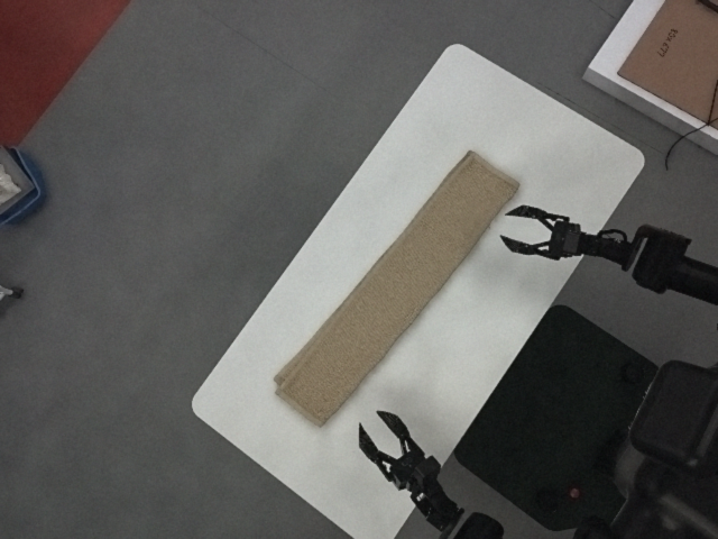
the brown towel near (396, 294) vs the point at (218, 122) nearer	The brown towel near (396, 294)
farther from lens, the point at (531, 220) or the white box near (616, 42)	The white box near (616, 42)
estimated depth of the blue bin near (39, 182)	2.6m
viewer distance to the point at (440, 147)	1.7m
estimated 3D distance, the brown towel near (396, 294) to the blue bin near (39, 182)	1.8m
